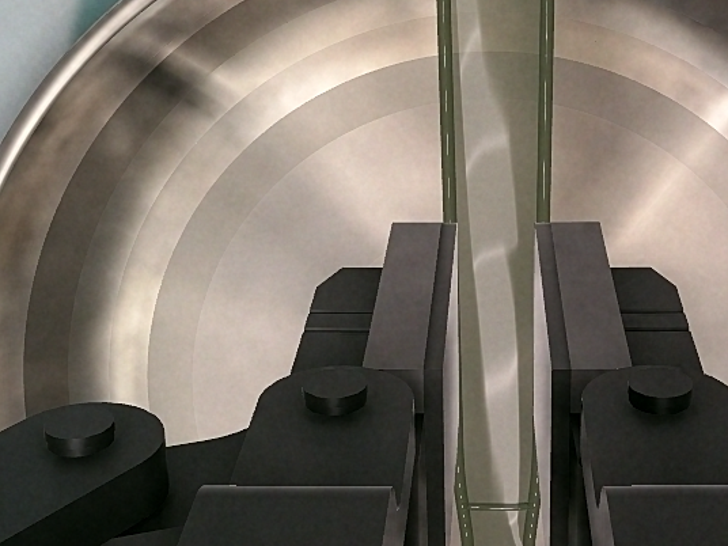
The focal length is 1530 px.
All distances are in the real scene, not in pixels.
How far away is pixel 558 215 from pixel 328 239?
3.0cm

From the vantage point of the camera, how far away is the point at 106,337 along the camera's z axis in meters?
0.207

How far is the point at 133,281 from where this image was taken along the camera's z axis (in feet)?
0.672

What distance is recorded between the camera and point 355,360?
0.446ft

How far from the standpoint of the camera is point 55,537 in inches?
4.17

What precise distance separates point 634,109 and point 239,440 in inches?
3.50

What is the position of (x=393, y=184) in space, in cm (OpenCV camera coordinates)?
(0.4, -1.1, 19.8)

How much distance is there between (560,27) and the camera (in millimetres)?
190

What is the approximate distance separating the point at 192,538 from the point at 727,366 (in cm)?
12.4

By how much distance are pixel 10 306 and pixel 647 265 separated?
0.082 metres

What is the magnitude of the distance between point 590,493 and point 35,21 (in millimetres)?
116

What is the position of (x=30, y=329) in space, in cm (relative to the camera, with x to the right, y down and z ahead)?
(-4.3, 0.7, 20.3)

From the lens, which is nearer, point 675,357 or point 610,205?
point 675,357

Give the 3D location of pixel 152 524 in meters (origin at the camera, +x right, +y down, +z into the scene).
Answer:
(-0.015, 0.018, 0.113)

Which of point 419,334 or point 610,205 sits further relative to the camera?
point 610,205

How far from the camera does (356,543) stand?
0.091 metres

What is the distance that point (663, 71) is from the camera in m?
0.191

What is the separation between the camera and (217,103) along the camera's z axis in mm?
196

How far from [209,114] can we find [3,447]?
0.089 metres

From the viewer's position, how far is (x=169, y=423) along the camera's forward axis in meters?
0.210
